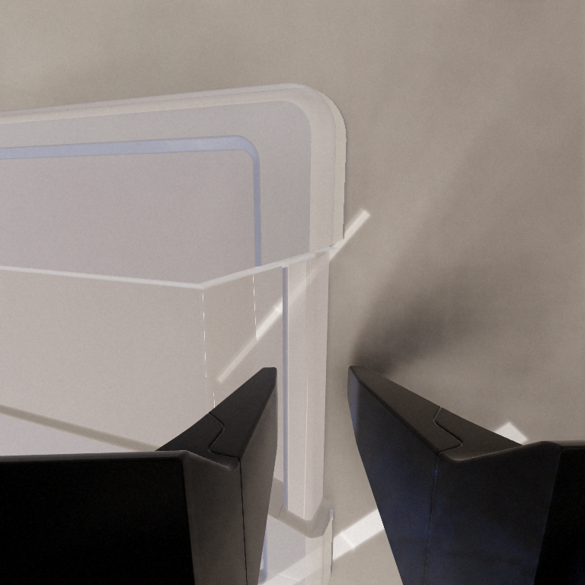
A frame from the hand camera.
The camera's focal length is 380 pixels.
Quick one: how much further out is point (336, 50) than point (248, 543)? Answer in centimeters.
2.9 cm
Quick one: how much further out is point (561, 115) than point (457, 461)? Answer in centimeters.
2.8 cm
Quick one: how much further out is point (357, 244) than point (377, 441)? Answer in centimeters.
2.0 cm
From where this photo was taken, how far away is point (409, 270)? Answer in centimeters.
10.0 cm
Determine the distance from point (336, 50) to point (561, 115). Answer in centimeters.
5.3 cm
